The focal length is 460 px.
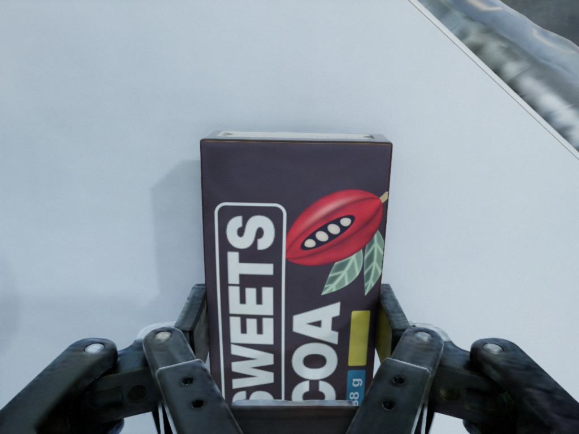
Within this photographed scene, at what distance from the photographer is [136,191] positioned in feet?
0.669

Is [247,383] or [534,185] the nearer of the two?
[247,383]

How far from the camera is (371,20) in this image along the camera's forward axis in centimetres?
18.5

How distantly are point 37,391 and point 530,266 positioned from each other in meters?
0.207

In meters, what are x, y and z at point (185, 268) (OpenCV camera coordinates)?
(-0.049, 0.024, 0.215)

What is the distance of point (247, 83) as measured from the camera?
0.191 metres

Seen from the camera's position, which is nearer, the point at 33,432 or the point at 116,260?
the point at 33,432

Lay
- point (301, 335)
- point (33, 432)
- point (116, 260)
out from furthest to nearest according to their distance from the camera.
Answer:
point (116, 260)
point (301, 335)
point (33, 432)

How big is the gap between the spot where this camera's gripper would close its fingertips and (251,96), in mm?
86

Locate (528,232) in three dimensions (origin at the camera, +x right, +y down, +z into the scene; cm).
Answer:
(11.1, 0.7, 21.3)

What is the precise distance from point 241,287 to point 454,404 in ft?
0.256

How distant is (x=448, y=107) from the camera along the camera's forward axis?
0.195 metres

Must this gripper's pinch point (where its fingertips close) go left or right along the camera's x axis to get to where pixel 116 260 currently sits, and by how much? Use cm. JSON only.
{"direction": "left", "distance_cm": 8.2}

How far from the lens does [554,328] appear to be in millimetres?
228

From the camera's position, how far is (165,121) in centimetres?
19.5

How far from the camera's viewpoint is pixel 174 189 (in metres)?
0.204

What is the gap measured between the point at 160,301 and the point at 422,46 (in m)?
0.164

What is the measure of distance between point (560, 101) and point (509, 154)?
0.133 feet

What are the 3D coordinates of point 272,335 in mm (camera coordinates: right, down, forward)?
(-6, 44, 170)

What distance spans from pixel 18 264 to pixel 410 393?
190 millimetres

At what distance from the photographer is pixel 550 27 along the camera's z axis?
0.515 m

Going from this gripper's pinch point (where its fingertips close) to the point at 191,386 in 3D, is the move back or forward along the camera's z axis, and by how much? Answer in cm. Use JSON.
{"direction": "back", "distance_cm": 8.1}

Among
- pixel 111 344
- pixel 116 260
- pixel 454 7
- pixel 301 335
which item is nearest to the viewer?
pixel 111 344

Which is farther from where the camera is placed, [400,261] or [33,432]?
[400,261]

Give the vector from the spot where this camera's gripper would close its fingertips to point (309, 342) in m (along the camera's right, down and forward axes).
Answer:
(0.006, 0.014, -0.016)

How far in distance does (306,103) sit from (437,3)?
2.81 inches

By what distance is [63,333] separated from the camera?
22.5 cm
